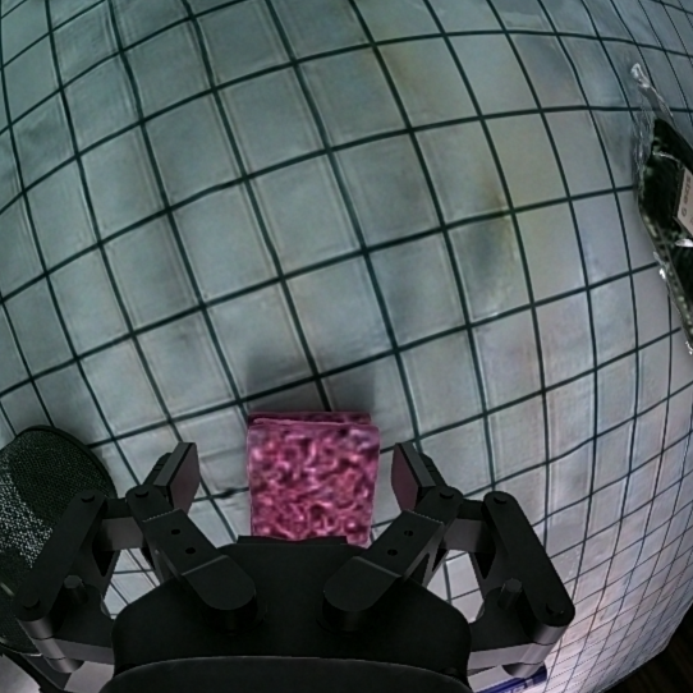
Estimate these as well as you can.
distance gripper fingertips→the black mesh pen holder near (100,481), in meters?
about 0.113 m
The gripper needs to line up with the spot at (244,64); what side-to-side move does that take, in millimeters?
23 mm to the left
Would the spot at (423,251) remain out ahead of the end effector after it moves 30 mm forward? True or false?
false
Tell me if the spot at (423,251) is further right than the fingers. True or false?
true
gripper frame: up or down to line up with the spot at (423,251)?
up
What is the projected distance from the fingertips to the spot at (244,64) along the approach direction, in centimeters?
about 1.8 cm
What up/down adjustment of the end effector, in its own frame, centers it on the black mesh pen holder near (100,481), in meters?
0.029 m down
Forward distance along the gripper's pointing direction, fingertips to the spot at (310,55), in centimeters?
about 1.8 cm
